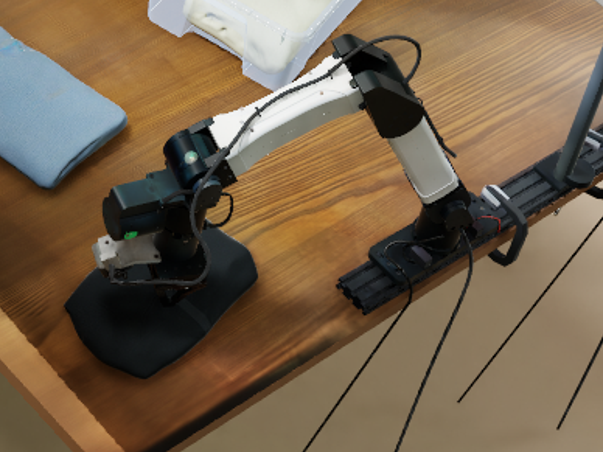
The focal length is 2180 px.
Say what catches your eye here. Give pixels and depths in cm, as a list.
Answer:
- folded blue cloth (56, 129): 297.5 cm
- clear plastic container (272, 59): 311.5 cm

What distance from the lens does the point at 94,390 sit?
2.767m

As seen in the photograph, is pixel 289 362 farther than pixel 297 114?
Yes

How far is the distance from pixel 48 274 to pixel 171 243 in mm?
252

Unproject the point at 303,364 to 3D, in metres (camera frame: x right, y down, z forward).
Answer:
(0.003, 0.181, 2.860)

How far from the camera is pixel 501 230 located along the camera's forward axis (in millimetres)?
3067

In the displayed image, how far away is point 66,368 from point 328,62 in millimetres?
531

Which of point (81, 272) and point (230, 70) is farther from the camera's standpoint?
point (230, 70)

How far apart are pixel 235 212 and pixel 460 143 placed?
1.234 feet

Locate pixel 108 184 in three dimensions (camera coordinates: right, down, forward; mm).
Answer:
(-266, -58, 2990)

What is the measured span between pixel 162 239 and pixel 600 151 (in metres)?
0.790

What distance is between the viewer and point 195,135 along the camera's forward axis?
2.610 meters

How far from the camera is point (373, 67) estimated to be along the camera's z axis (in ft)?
8.733

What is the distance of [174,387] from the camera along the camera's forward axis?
2.794 meters

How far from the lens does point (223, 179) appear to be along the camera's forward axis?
2610mm

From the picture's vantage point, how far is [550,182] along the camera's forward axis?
122.71 inches

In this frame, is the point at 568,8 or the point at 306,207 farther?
the point at 568,8

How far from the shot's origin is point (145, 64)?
3.148 meters
